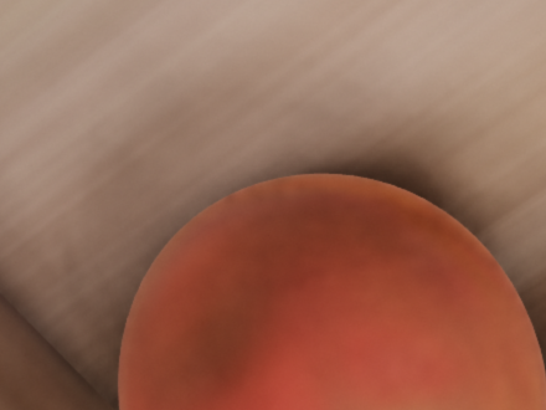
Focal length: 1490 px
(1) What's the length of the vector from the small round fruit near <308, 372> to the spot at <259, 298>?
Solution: 0.4 inches
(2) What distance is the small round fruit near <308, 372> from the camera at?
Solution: 6.4 inches
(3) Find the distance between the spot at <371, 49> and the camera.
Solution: 7.4 inches
